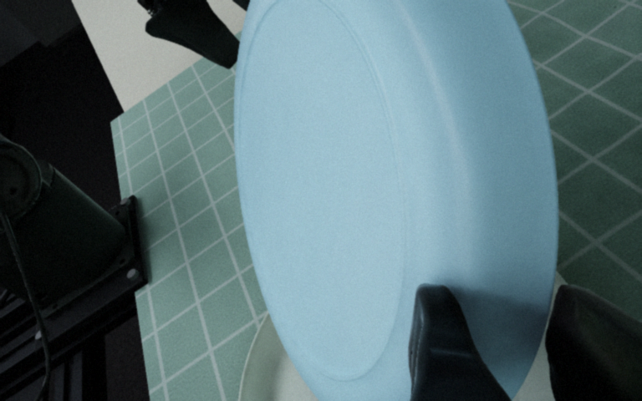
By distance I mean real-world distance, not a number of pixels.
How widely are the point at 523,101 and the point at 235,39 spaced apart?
345 mm

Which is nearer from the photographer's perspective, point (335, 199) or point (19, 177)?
point (335, 199)

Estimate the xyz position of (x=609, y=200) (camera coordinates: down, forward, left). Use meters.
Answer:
(0.000, 0.295, -0.163)

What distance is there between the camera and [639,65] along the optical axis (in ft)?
1.13

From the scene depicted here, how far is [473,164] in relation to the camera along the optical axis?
10.9 centimetres

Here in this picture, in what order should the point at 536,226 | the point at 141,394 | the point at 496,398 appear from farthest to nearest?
the point at 141,394 → the point at 536,226 → the point at 496,398

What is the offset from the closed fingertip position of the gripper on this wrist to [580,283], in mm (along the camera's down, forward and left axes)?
(17, 151, -96)

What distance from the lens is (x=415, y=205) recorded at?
0.12m

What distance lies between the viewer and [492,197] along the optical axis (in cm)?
10.9

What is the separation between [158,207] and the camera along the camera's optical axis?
1.630 feet

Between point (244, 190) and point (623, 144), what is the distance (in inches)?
9.11

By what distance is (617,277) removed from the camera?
0.27 metres

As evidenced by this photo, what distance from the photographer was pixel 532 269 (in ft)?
0.37

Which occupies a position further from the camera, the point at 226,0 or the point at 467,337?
the point at 226,0

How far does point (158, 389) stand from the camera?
357mm

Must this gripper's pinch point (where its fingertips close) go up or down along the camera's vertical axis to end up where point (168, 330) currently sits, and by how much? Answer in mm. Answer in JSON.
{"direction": "down", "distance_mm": 70}

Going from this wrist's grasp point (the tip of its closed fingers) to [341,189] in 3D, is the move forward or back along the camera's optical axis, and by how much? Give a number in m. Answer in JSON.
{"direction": "forward", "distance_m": 0.034}

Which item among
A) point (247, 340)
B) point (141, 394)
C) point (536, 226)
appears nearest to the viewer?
point (536, 226)

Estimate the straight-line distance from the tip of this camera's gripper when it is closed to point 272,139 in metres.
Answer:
0.11

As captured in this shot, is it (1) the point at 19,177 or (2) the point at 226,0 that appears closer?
(1) the point at 19,177

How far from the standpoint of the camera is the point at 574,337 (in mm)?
107

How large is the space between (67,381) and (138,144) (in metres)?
0.26

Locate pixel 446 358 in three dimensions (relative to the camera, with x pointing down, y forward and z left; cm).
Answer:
(2.5, 8.2, -2.0)

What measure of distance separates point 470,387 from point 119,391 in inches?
60.50

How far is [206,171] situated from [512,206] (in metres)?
0.42

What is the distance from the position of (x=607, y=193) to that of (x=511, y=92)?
0.23m

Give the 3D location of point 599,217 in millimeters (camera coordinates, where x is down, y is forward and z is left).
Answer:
(10, 291, -156)
